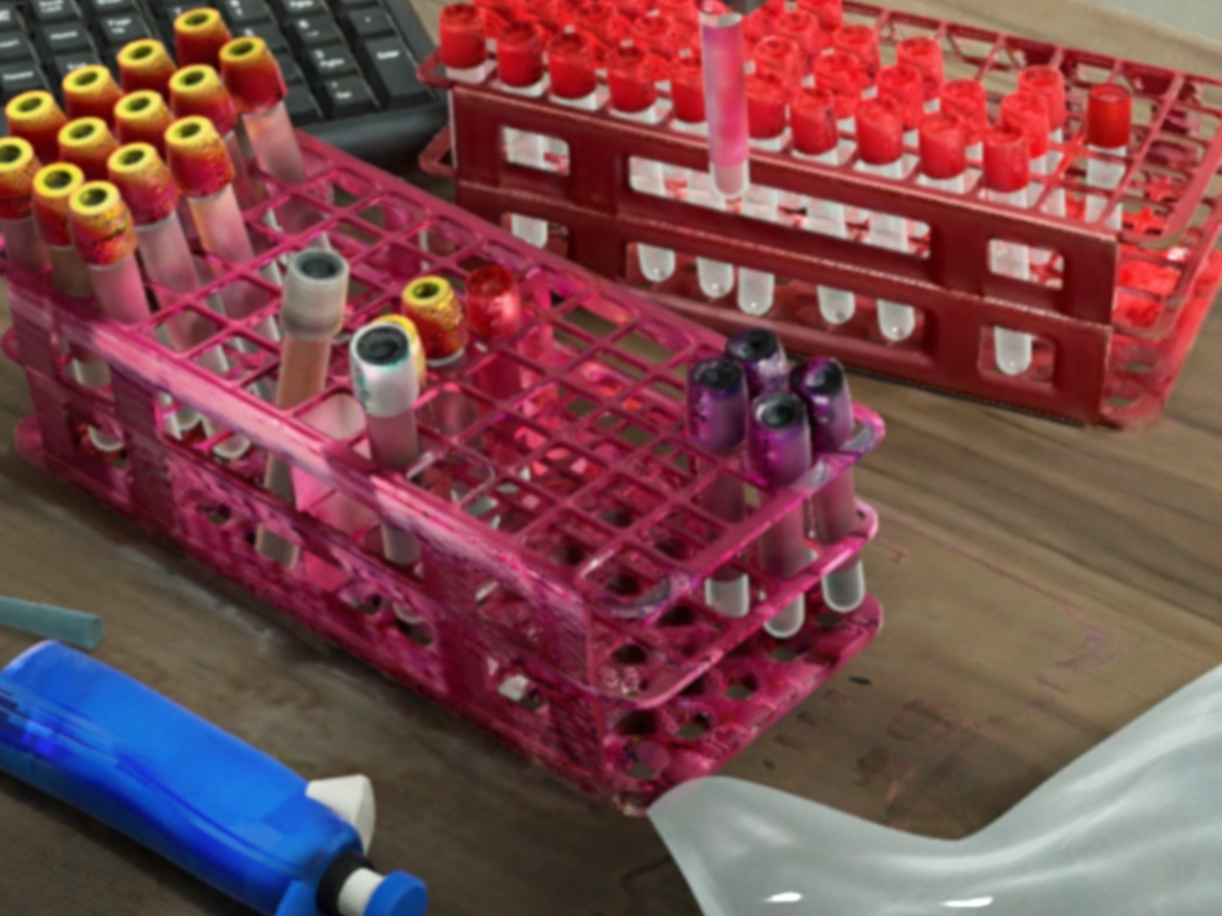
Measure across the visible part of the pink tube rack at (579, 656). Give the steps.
Physical size ≈ 12.2 cm
Edges: (317, 632), (543, 249)
Size in pixels = √((543 − 317)² + (632 − 249)²) = 445 px
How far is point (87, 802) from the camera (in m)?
0.794
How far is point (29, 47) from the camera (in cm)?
106.9
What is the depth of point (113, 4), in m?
1.093
